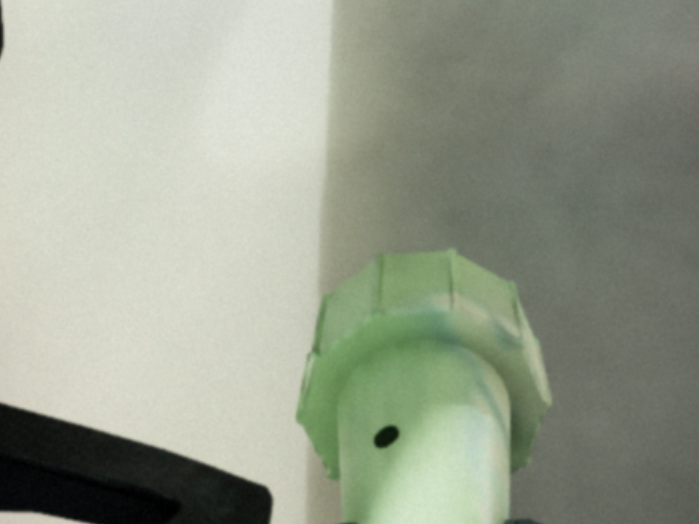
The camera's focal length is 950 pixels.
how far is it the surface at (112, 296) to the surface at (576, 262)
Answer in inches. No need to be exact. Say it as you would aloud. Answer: Seven inches.
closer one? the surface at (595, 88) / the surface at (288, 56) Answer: The surface at (595, 88).
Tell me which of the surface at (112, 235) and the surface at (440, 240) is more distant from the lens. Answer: The surface at (112, 235).
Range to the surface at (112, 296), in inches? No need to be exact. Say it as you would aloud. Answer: Fourteen inches.
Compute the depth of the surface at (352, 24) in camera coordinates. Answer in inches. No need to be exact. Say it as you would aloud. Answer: Eleven inches.
